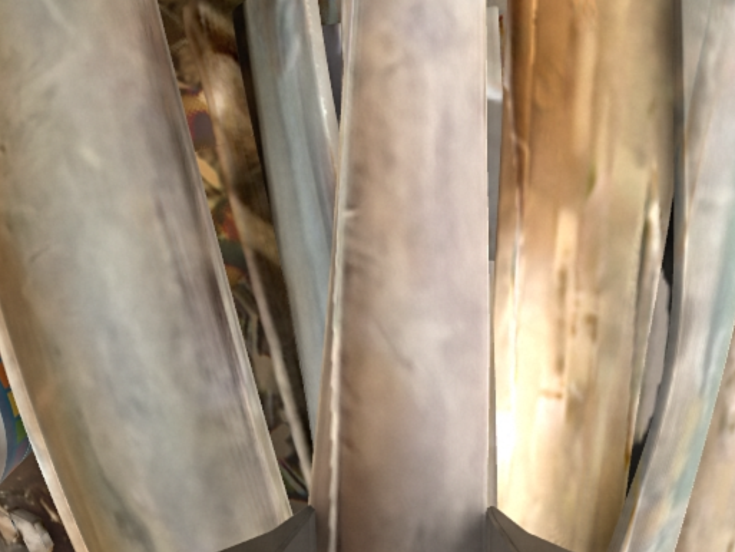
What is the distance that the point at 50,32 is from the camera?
0.228 m

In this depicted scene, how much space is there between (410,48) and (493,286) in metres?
0.133

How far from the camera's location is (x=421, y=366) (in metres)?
0.174

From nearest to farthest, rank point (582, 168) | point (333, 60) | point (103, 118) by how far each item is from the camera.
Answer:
point (103, 118) < point (582, 168) < point (333, 60)

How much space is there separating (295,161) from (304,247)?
0.037 meters

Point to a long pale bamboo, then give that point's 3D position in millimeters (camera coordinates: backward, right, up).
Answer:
(400,197), at (-172, 8, 19)

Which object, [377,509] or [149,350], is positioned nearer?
[377,509]

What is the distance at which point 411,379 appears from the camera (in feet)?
0.572

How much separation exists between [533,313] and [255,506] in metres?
0.134

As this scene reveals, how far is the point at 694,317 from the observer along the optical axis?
0.253m

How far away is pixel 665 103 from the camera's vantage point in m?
0.254

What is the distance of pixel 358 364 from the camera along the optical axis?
0.177 meters

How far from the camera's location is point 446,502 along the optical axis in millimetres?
178

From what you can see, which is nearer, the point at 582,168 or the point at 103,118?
the point at 103,118

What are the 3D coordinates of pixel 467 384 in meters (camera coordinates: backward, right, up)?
(-0.178, 0.025, -0.027)

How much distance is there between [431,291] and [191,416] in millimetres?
126

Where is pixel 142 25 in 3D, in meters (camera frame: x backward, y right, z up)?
(-0.253, -0.086, 0.094)

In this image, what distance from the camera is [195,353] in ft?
0.855
